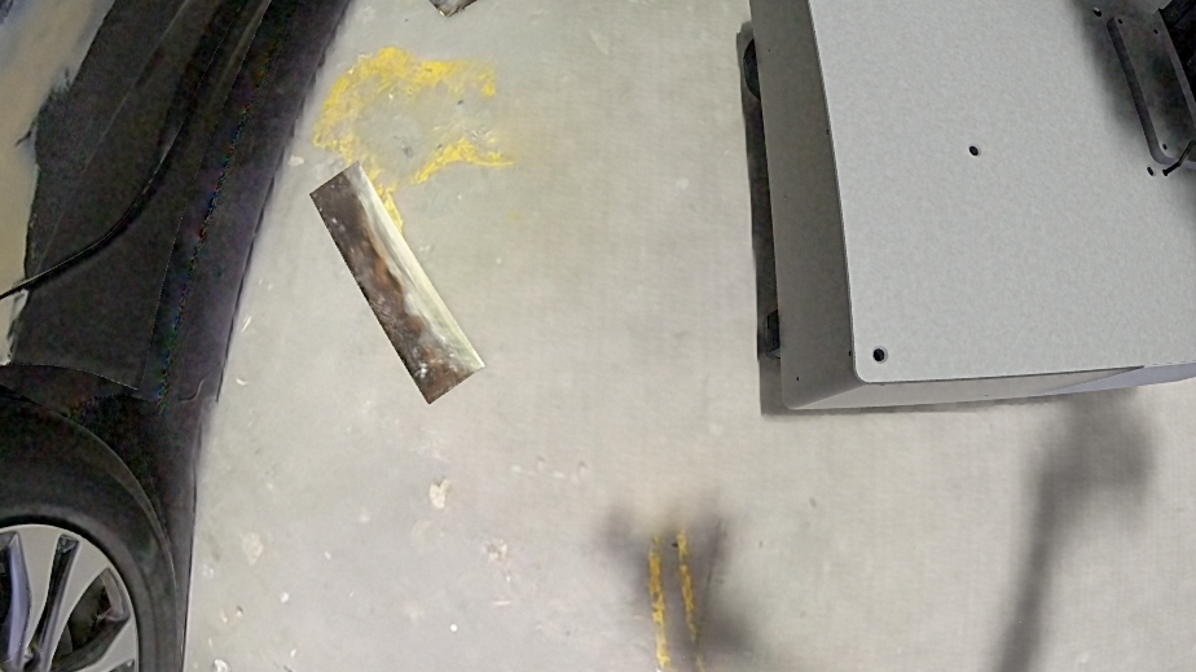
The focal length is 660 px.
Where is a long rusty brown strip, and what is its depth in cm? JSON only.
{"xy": [354, 216], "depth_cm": 87.5}
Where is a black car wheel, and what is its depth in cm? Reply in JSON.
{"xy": [88, 496], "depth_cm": 53.0}
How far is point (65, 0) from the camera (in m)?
0.394
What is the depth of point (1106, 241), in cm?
45.0
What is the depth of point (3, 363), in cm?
40.2
